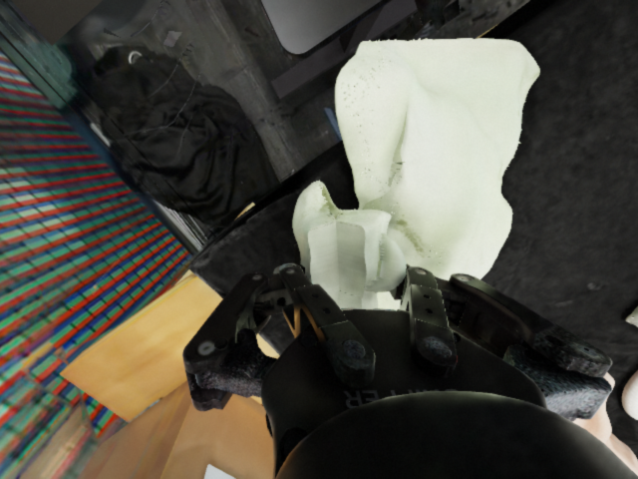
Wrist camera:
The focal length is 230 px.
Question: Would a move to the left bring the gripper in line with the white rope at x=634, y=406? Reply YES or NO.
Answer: NO

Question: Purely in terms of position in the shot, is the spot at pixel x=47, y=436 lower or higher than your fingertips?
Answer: lower

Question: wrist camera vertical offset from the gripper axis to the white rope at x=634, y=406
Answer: down by 19.0 cm

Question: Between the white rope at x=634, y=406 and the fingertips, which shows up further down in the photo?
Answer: the white rope at x=634, y=406

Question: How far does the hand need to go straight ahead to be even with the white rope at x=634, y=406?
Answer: 3.0 cm

